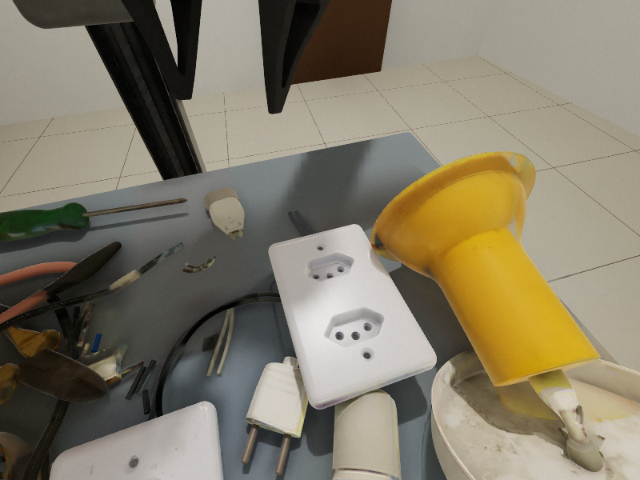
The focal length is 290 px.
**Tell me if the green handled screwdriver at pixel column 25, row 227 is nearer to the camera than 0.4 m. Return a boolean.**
True

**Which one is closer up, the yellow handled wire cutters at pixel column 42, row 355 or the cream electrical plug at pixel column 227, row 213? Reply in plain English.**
I'd say the yellow handled wire cutters.

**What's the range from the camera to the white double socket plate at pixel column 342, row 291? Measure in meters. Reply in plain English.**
Approximately 0.19 m.

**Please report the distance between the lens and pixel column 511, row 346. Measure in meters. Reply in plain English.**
Depth: 0.14 m.

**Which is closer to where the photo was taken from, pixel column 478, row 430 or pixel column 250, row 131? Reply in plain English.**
Should be pixel column 478, row 430.

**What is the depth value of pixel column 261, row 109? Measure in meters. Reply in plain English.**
Estimated at 1.91 m.

